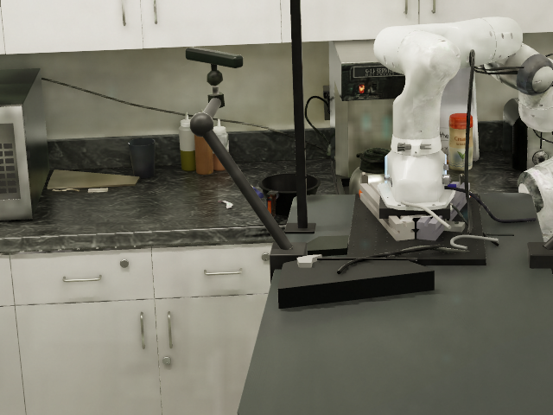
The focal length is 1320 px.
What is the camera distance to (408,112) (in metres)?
3.066

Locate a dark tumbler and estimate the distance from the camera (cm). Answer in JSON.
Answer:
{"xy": [143, 146], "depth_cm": 408.7}

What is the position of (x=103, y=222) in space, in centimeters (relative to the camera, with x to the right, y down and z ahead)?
(-49.5, 4.3, 376.5)

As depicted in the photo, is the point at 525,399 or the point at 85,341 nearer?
the point at 525,399

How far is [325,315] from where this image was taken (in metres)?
2.683

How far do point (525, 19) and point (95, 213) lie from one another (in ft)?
4.516

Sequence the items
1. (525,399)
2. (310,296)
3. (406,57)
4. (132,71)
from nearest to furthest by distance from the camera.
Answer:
(525,399) → (310,296) → (406,57) → (132,71)

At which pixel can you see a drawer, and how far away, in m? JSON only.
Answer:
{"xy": [34, 279], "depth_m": 3.729}

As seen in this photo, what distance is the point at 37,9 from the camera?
147.90 inches

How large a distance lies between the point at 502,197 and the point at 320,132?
3.310 feet

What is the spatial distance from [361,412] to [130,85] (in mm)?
2123

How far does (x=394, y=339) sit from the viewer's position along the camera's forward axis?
8.401 ft

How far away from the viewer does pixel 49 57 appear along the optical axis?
162.77 inches

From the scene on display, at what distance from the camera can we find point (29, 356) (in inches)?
149.79

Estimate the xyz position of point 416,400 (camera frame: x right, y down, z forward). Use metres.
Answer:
(0.247, 0.340, 2.319)

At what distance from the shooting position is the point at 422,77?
9.826ft

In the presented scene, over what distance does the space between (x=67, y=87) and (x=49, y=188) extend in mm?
341

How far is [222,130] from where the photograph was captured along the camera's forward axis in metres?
4.147

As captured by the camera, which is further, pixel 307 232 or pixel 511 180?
pixel 511 180

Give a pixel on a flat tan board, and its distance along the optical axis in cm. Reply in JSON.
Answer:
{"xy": [62, 175], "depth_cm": 416.5}
